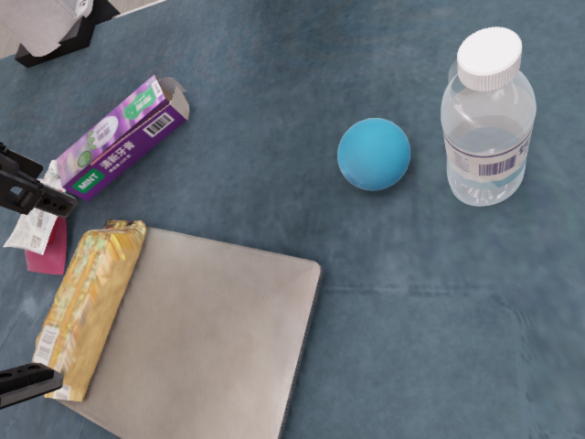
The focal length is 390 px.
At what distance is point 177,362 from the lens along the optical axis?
1.279 feet

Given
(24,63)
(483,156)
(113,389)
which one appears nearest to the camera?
(483,156)

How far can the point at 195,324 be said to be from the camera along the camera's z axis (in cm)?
39.6

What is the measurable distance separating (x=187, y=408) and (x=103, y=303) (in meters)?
0.15

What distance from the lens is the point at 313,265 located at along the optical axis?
366 millimetres

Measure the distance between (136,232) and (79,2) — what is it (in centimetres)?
51.1

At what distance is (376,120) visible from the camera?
340mm

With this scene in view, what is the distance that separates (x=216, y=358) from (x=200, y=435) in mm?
67

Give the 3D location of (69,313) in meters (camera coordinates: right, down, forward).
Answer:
(-0.236, 0.099, 0.417)

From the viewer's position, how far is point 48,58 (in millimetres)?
732

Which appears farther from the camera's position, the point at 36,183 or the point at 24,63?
the point at 24,63

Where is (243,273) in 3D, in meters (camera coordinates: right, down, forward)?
(-0.049, 0.053, 0.393)

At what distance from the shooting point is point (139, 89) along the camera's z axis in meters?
0.52

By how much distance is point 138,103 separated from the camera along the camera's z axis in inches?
20.07

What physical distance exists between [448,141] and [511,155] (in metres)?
0.04

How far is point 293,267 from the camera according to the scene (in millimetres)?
373
